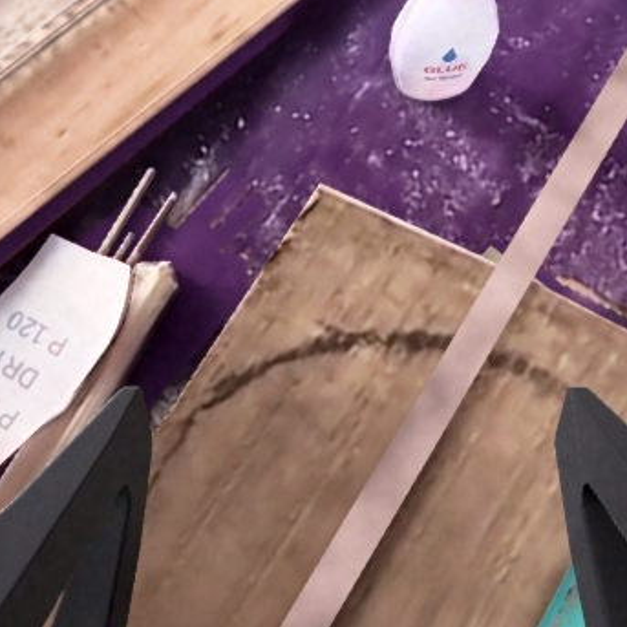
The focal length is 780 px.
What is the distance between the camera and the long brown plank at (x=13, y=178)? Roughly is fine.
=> Roughly 34 cm.
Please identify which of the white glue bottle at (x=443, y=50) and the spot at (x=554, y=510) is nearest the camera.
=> The spot at (x=554, y=510).
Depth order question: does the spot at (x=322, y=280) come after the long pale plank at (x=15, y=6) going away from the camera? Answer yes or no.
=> No.
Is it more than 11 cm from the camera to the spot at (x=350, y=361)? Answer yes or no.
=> Yes.
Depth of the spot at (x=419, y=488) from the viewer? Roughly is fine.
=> Roughly 26 cm.
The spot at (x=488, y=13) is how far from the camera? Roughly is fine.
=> Roughly 31 cm.
